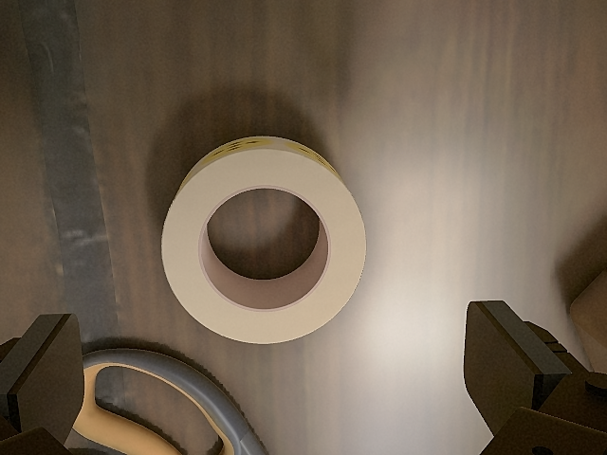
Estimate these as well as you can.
Q1. Vertical offset of point (x=341, y=375) w.r.t. gripper axis, end-effector frame. (Unit: cm) Round it.
A1. Down by 5 cm

Q2. Where do I need to move, side to side and up and down, to be pointing at point (x=335, y=382) in cm? Round it.
A2. Right by 2 cm / down by 6 cm

Q3. Is it a move to the right to line the TCP up with the white tape roll at (x=333, y=275)? (yes/no)
A3. Yes

Q4. For point (x=117, y=360), what's the left/right correction for the gripper in cm? Round it.
A4. Left by 5 cm

Q5. How far in front of the end effector tip, along its axis, is point (x=341, y=375) in cm? Round it.
A5. 8 cm

Q6. Quick check: fingertips to the white tape roll at (x=333, y=275), along the approach axis, how far in cm? Round it.
A6. 6 cm

